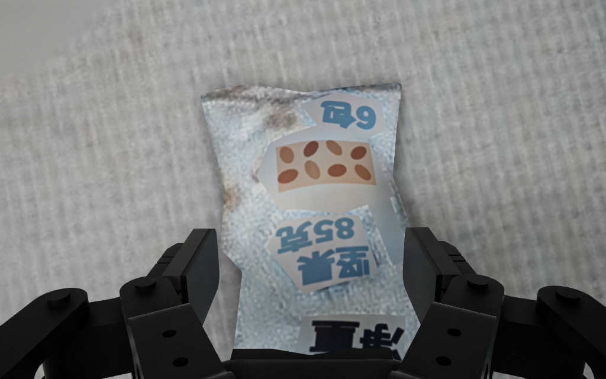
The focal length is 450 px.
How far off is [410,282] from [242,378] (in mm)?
80

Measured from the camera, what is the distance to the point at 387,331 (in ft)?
0.71

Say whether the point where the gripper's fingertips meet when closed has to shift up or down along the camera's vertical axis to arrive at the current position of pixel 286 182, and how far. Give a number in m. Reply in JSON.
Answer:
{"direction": "up", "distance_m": 0.026}

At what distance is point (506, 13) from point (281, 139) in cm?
14.8

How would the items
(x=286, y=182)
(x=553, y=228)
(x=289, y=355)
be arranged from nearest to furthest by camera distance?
1. (x=289, y=355)
2. (x=286, y=182)
3. (x=553, y=228)

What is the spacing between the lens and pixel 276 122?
0.24 meters

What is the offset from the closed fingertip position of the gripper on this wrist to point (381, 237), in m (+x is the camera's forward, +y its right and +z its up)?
(0.067, 0.036, -0.001)

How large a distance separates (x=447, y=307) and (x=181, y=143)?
19.6 centimetres

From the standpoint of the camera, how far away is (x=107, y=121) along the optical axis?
10.01 inches

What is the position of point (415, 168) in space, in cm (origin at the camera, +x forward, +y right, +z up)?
(25.2, 6.3, 1.2)

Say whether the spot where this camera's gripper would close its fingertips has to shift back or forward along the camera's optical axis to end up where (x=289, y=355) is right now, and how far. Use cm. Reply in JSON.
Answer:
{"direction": "back", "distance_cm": 6.7}

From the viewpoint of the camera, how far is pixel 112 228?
0.25m

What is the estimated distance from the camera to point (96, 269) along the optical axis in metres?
0.25

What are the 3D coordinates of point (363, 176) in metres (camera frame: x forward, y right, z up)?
(0.228, 0.031, 0.007)

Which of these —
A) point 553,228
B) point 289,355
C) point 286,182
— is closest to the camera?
point 289,355

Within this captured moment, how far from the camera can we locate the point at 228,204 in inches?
9.31

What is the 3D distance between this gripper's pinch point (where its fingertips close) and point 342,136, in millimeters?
94

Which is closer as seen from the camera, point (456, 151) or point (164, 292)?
point (164, 292)

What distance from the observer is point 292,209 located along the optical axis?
0.22 meters

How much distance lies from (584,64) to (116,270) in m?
0.29

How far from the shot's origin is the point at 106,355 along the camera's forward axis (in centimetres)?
10.5

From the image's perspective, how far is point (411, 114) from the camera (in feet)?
0.83

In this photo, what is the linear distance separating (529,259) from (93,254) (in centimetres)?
24.2

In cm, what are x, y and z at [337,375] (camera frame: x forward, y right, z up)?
(8.0, 0.6, -3.3)

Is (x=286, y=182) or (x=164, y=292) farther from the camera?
(x=286, y=182)

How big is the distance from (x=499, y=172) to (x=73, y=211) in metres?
0.24

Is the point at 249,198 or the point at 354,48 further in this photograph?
the point at 354,48
